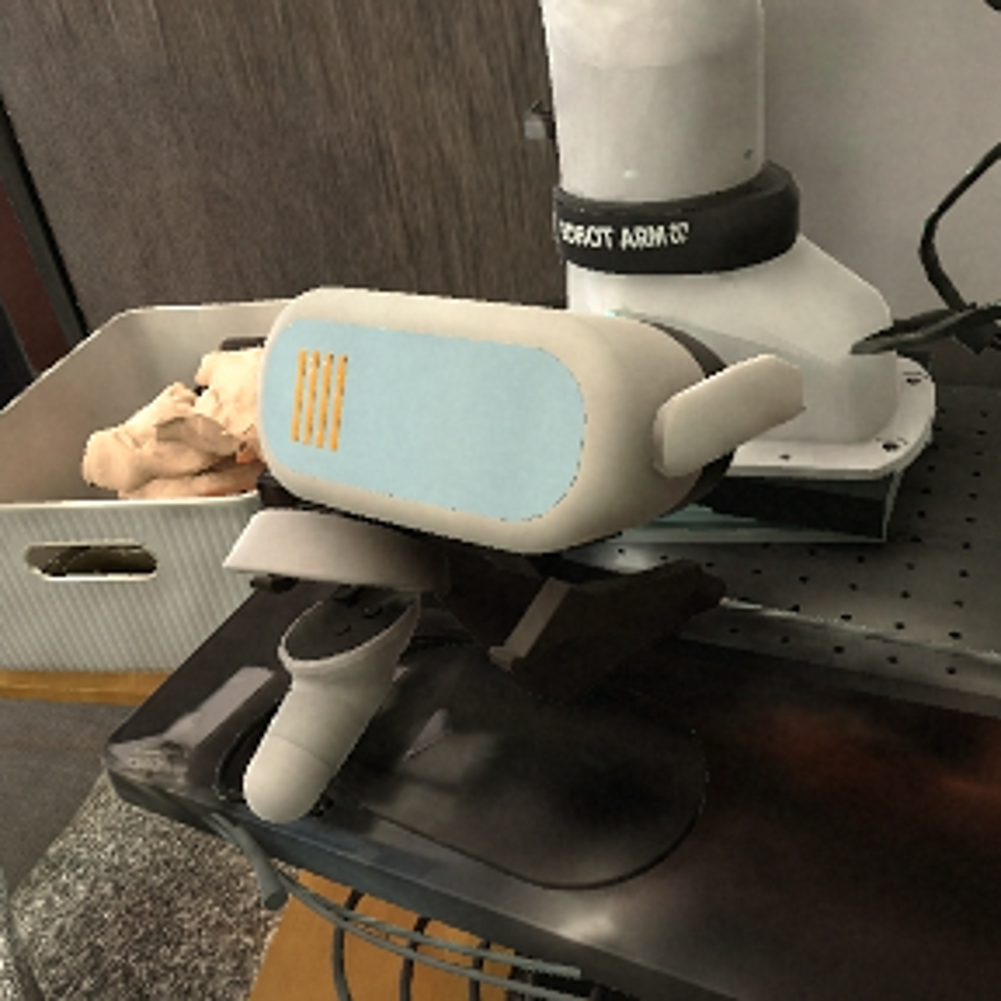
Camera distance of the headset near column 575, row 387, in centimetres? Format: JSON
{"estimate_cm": 31.5}
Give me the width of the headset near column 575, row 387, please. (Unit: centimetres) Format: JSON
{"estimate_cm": 8.0}
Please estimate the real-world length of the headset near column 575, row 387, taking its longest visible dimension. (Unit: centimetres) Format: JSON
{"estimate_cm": 17.7}
